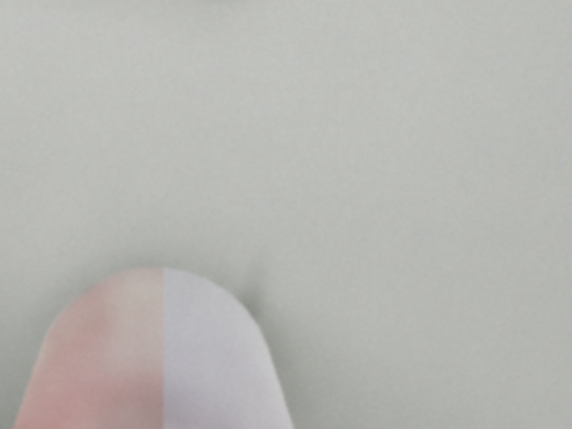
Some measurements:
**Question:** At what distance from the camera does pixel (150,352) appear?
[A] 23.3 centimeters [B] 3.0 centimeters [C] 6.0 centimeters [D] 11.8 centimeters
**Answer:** [D] 11.8 centimeters

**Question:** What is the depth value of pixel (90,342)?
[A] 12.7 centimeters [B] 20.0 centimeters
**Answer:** [A] 12.7 centimeters

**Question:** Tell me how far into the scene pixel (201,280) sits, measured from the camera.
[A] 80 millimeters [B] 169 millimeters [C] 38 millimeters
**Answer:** [B] 169 millimeters

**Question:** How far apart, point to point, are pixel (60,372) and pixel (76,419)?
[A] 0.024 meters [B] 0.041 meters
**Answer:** [A] 0.024 meters

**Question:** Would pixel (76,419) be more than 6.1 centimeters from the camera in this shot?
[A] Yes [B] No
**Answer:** [A] Yes

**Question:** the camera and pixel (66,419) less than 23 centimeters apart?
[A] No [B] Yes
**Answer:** [B] Yes

